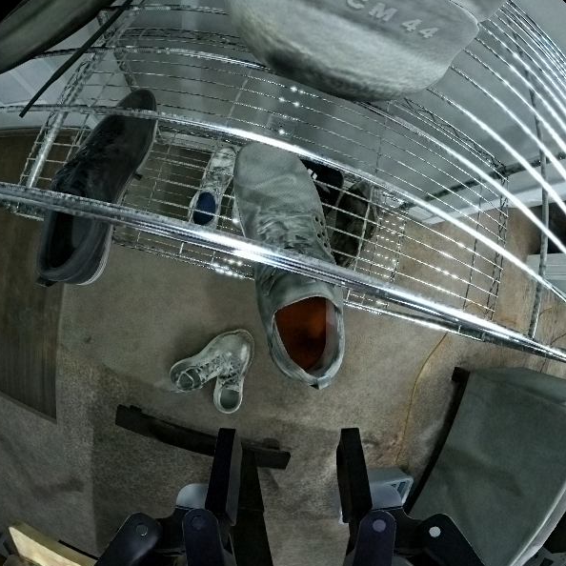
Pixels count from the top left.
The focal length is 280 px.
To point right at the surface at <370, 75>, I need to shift 2.1 cm right and 13.1 cm up.
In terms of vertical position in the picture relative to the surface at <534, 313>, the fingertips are further down.
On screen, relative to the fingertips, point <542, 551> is lower.
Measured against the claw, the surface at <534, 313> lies right.
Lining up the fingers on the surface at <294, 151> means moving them 0.1 cm right and 10.9 cm up.
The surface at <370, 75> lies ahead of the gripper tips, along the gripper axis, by 0.6 cm.
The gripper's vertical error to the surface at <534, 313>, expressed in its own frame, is 4.5 cm up.
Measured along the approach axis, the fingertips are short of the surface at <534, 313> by 2.6 cm.
